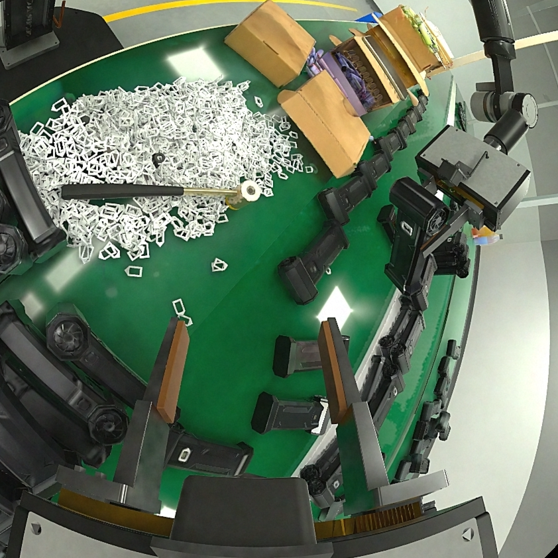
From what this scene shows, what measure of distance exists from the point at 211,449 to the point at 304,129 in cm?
48.4

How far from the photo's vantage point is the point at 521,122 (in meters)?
0.244

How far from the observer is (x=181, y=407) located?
0.320m

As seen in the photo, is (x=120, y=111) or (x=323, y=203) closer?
(x=120, y=111)

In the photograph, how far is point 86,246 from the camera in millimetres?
232

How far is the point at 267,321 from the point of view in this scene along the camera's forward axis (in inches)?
16.29

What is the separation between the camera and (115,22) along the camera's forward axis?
0.739 m

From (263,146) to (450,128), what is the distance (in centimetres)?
28.0

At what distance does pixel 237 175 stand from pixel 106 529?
0.373m

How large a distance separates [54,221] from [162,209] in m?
0.120

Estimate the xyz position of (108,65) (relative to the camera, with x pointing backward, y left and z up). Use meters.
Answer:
(-0.232, 0.209, 0.267)

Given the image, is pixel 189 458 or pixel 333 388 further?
pixel 189 458

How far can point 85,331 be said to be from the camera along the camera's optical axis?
0.189 m

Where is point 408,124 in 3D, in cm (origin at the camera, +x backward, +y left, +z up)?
(-79.6, -45.5, 51.8)

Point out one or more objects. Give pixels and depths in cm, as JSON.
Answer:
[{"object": "flat tablet panel", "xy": [384, 59], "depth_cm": 45.5}]

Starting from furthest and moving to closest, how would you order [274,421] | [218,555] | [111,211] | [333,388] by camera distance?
[274,421] → [111,211] → [333,388] → [218,555]

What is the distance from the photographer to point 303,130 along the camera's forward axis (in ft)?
1.326

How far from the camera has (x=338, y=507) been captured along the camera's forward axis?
0.490 meters
